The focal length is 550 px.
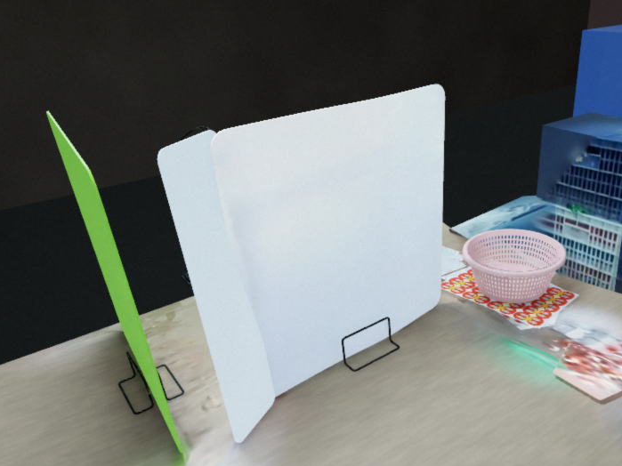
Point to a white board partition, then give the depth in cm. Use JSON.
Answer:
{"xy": [322, 211], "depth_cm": 121.7}

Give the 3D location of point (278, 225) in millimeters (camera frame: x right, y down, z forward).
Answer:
(-66, -15, 1163)

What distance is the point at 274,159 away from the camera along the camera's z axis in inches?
43.87

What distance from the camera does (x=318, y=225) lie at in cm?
122.2

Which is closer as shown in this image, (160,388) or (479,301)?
(160,388)

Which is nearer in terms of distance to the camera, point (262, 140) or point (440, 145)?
point (262, 140)

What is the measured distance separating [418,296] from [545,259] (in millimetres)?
454

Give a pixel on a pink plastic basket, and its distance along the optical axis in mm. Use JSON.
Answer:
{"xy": [504, 277], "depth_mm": 1465}

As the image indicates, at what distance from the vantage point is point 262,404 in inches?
48.85

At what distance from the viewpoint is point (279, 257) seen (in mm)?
1189

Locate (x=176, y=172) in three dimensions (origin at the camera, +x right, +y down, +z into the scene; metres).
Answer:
(-0.220, -0.098, 0.982)

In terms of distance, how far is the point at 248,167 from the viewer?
108.7 cm

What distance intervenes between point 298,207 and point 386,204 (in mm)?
244

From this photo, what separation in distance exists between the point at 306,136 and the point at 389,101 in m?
0.221

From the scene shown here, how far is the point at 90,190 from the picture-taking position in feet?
3.163

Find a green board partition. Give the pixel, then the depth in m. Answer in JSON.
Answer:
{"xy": [91, 190], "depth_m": 0.947}

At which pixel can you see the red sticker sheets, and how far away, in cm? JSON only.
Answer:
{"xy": [458, 285], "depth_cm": 165.3}

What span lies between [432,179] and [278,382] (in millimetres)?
635

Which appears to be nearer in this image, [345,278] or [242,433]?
[242,433]

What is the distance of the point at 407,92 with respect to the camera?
1.252 meters

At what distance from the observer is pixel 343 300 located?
4.368 ft
